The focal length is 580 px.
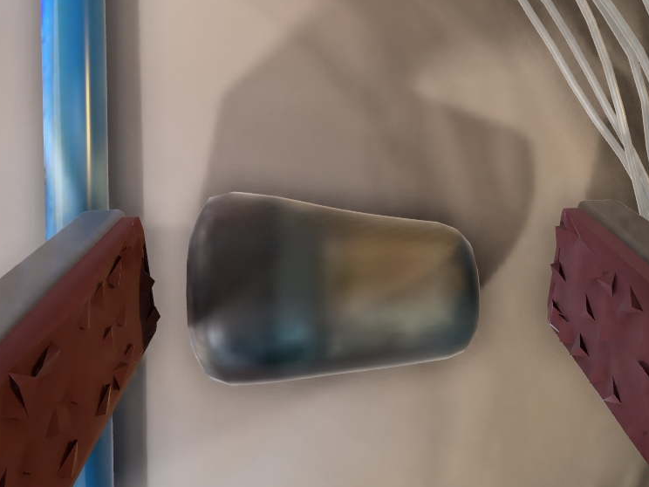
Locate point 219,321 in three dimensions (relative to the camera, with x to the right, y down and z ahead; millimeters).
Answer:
(-12, 9, 68)

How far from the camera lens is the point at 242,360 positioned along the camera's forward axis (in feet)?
0.23

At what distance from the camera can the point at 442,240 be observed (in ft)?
0.25

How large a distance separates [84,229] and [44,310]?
0.060ft

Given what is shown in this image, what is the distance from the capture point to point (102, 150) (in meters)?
0.09

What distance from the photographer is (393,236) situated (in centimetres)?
7.4

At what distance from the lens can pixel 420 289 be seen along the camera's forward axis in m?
0.07

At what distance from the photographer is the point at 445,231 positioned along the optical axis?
7.6cm

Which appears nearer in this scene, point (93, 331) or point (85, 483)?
point (93, 331)

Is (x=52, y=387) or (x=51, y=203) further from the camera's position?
(x=51, y=203)

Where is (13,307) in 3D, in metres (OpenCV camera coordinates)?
(-0.027, 0.006, 0.051)

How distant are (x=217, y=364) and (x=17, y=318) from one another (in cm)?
2.6

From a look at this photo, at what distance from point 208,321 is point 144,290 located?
11 millimetres

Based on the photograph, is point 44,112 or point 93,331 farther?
point 44,112

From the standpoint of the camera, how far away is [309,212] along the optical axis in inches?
2.92

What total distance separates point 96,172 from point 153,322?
26 millimetres

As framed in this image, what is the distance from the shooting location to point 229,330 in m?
0.07
